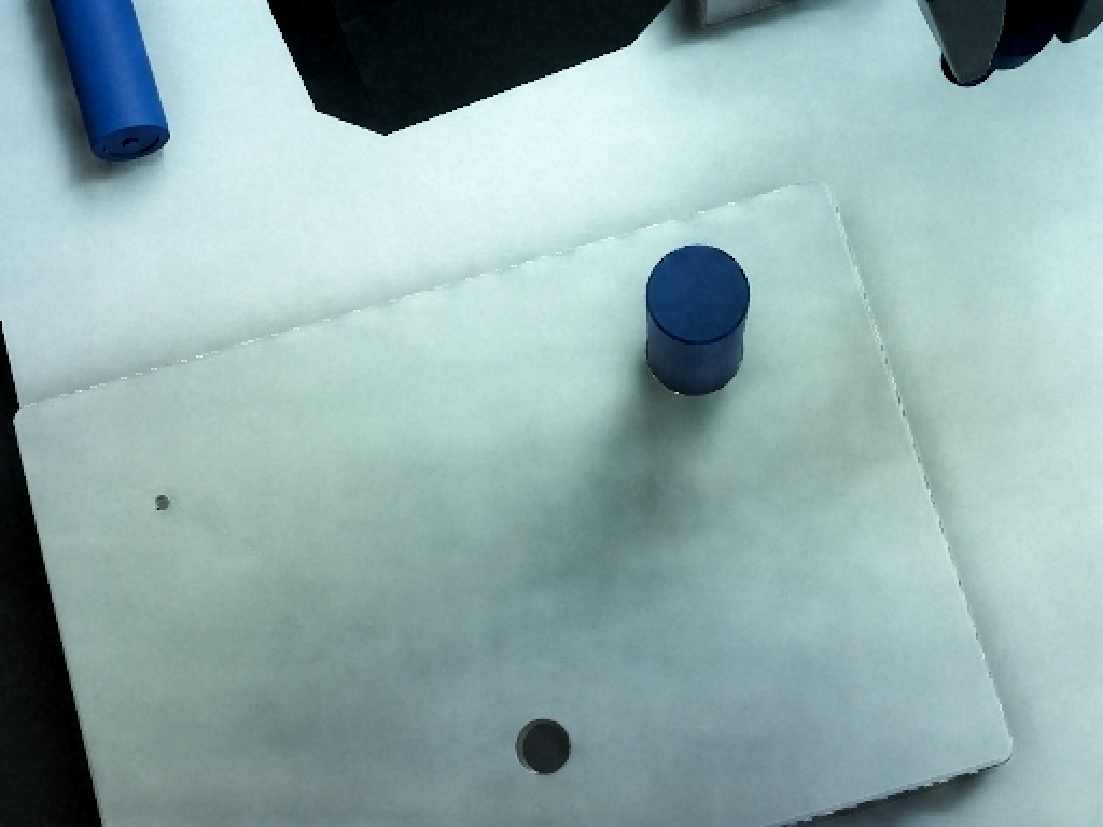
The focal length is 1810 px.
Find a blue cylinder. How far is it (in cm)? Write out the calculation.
Pixel: (701, 283)
Endpoints: (646, 319), (744, 319)
Apparent size = 744 - 646 = 98 px
True size ≈ 1.5 cm
Depth = focal length · true size / apparent size = 1810 · 1.5 / 98 = 27.7 cm
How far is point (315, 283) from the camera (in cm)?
33.5
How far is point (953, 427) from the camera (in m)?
0.322
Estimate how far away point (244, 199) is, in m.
0.339
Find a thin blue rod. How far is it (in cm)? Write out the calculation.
Pixel: (126, 74)
Endpoints: (73, 85), (150, 63)
Apparent size = √((150 - 73)² + (85 - 63)²) = 80 px
True size ≈ 1.5 cm
Depth = focal length · true size / apparent size = 1810 · 1.5 / 80 = 33.9 cm
